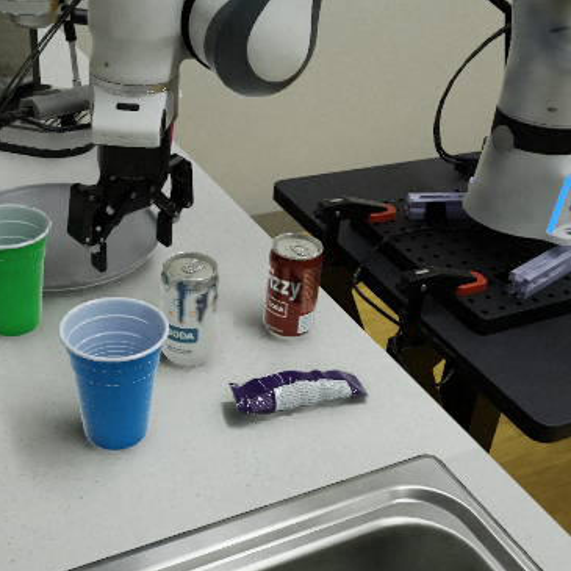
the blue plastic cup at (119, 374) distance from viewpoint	66.5 cm
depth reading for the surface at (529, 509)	71.5 cm
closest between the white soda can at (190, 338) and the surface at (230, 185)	the white soda can at (190, 338)
